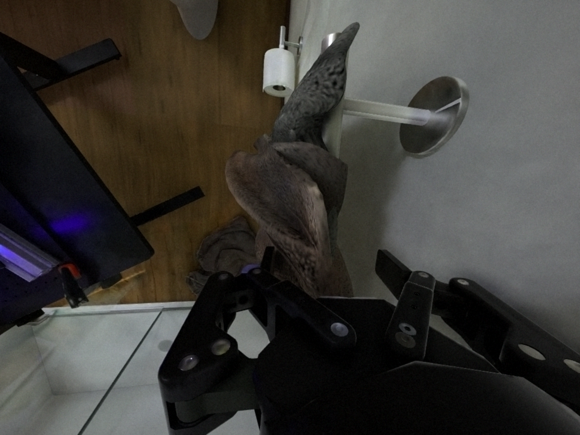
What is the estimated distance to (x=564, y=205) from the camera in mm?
83

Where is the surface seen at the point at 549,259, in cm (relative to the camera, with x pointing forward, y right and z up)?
(8.7, 12.1, -2.0)

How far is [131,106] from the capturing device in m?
1.01

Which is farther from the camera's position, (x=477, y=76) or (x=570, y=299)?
(x=477, y=76)

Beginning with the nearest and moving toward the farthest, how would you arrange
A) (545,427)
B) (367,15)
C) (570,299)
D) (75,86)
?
1. (545,427)
2. (570,299)
3. (367,15)
4. (75,86)

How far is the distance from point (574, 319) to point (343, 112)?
155 mm

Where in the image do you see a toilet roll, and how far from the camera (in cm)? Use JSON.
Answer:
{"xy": [274, 65], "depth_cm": 60.6}

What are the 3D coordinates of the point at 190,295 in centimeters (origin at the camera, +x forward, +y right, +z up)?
(134.3, -71.9, -56.4)

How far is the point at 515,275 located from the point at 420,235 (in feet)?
0.20

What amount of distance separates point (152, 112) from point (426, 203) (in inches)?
53.71

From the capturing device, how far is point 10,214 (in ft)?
1.37

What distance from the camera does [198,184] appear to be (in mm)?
1166

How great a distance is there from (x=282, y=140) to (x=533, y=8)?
14.4 centimetres

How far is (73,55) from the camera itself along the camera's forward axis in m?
0.87

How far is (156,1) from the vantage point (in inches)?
36.31

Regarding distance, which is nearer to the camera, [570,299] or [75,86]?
[570,299]

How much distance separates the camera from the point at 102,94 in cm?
97.7

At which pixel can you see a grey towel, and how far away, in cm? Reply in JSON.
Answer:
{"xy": [301, 117], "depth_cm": 11.2}

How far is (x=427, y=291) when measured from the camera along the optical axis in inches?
3.47
